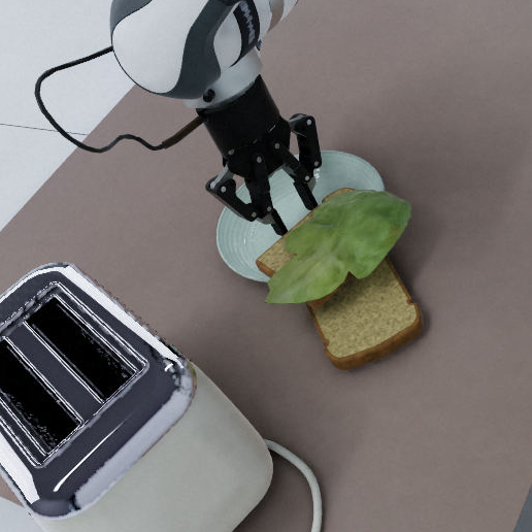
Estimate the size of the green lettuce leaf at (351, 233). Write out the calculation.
Actual size ~ 17.2 cm
Edges: (273, 304), (395, 194)
Apparent size = sqrt((395 - 273)**2 + (304 - 194)**2) = 164 px
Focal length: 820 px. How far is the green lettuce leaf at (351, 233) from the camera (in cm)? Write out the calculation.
Distance from the camera = focal length * actual size / apparent size = 820 * 17.2 / 164 = 86.0 cm
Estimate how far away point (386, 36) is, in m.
1.17
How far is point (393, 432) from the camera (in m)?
0.74
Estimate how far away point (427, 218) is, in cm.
90.3
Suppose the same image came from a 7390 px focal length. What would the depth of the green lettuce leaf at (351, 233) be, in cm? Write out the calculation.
Distance from the camera = focal length * actual size / apparent size = 7390 * 17.2 / 164 = 775.0 cm
